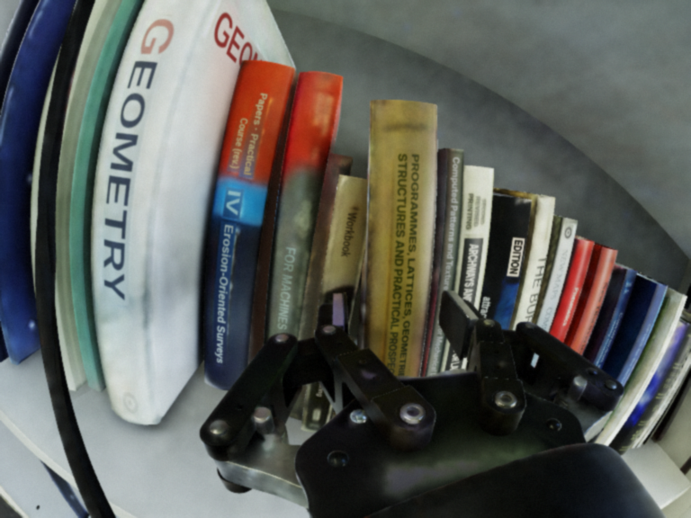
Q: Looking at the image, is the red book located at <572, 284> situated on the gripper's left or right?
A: right
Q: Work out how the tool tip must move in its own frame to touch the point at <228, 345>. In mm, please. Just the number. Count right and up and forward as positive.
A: (-112, -46, 28)
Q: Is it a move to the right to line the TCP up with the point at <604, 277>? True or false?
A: True
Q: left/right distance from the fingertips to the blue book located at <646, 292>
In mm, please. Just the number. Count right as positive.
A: 257
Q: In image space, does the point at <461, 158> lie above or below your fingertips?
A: Above
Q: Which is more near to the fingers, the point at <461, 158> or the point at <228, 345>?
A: point at <461, 158>
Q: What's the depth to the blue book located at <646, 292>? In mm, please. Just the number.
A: 182
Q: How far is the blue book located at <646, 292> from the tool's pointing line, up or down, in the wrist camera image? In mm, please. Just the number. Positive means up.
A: -9
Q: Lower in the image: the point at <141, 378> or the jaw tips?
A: The point at <141, 378>
